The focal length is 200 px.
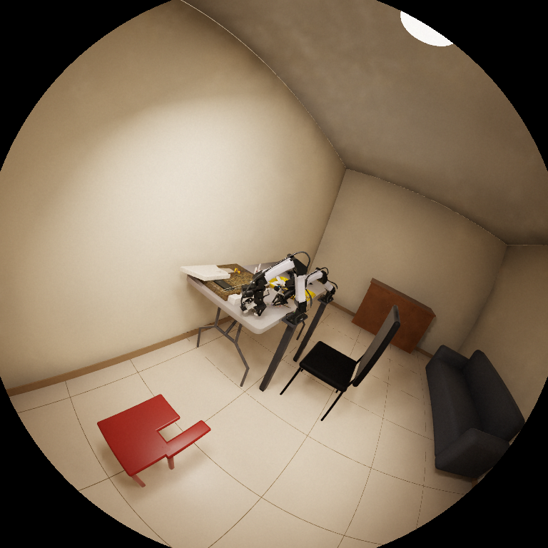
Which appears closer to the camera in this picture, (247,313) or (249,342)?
(247,313)

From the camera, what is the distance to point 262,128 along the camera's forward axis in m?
1.443

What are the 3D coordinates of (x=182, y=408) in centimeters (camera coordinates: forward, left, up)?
(115.1, 67.8, -99.4)

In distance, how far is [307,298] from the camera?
1.754 m

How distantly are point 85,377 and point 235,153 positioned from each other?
2.158 meters

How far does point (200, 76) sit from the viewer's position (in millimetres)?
782

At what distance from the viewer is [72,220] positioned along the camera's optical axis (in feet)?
2.158

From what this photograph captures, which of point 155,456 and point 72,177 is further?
point 72,177

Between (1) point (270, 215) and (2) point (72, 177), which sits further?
(1) point (270, 215)

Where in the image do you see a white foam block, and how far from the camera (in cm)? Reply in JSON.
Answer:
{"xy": [202, 270], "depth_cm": 136.9}

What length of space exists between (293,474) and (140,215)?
6.510 feet

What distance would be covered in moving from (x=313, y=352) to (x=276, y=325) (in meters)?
1.113

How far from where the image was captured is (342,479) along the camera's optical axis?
2.825 ft

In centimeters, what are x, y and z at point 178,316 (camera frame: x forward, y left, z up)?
(167.0, 87.6, -38.7)

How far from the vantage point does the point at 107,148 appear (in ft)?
2.131

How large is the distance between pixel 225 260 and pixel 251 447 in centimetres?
162.8

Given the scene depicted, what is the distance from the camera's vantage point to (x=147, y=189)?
3.217 ft

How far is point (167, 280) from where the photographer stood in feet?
4.654
